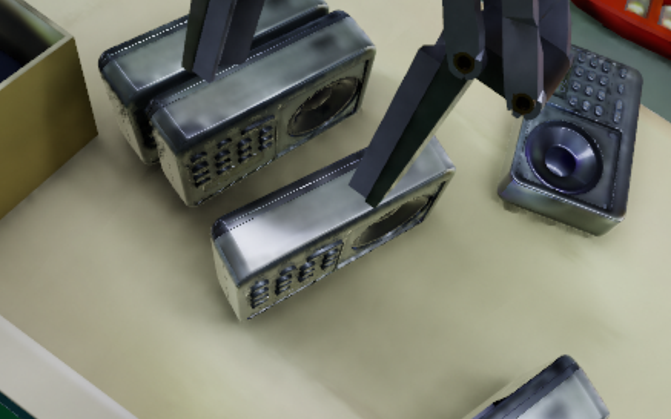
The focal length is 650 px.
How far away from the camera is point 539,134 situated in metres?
0.359

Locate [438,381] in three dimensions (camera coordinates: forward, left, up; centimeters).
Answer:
(33.4, -5.3, -8.2)

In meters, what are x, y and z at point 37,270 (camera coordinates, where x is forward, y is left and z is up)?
(0.338, 0.134, -0.024)

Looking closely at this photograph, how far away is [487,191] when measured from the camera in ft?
1.224

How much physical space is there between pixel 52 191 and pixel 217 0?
0.610ft

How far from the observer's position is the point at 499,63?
160mm

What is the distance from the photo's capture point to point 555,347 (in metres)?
0.344

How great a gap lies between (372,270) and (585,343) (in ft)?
0.392

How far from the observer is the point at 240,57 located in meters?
0.236

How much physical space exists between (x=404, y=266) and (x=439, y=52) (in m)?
0.192

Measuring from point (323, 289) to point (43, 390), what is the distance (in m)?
0.125

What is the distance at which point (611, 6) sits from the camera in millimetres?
1349

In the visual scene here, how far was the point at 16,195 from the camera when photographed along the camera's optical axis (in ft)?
1.116

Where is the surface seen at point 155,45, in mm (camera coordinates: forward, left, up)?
(306, 80, 77)

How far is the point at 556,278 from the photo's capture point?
1.173ft

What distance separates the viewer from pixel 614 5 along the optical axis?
1.351m
